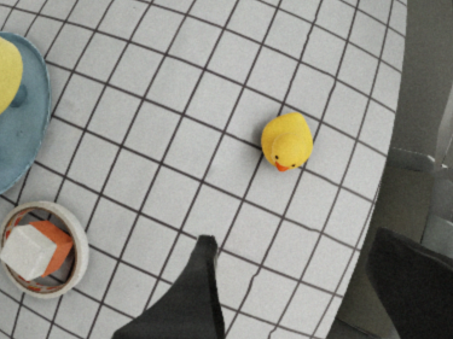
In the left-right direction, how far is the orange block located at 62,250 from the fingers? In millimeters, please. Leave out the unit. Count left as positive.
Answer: 156
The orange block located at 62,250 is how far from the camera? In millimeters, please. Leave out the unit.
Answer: 249
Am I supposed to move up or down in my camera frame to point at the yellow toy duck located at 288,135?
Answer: up
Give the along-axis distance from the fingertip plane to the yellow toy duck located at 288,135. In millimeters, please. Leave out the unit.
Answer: 132
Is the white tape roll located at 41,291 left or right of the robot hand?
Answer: left
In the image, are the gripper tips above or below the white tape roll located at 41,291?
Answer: above
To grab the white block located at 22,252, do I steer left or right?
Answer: left
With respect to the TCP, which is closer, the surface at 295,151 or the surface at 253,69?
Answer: surface at 295,151
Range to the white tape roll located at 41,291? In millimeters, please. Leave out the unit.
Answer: 255
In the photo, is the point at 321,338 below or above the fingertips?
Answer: below
